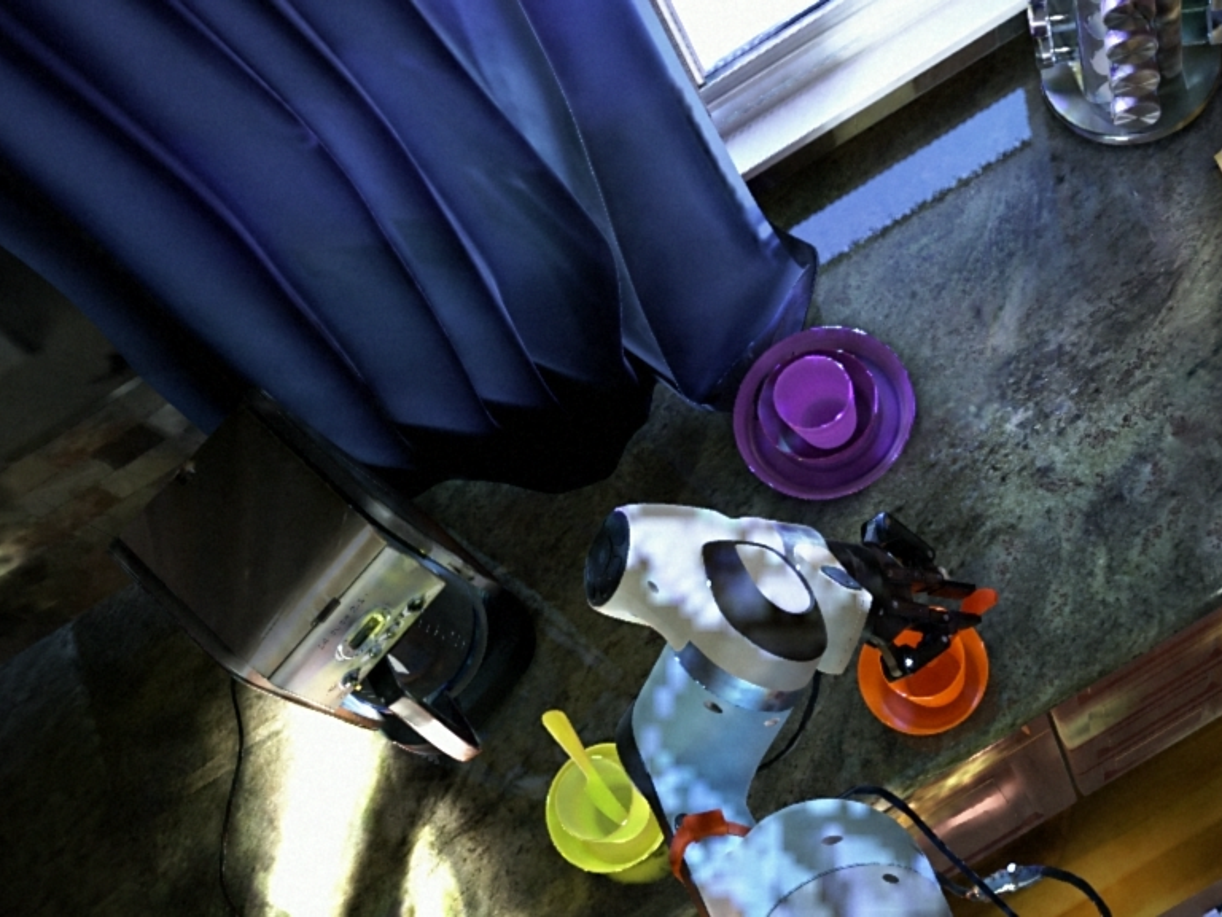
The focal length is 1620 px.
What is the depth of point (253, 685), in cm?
137.7
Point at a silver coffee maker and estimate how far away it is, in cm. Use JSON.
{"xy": [242, 527], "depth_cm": 136.9}
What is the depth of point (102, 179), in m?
1.23
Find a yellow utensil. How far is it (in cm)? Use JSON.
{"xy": [557, 720], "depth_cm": 145.8}
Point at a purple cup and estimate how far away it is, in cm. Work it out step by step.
Position in the image: (810, 413)
Opposite edges: (786, 367), (852, 433)
Size in pixels = √((852 - 786)² + (433 - 367)²) = 93 px
Physical size ≈ 9.7 cm
Distance from the camera = focal length × physical size / size in pixels = 1620 × 9.7 / 93 = 169.0 cm
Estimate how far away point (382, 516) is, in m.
1.38
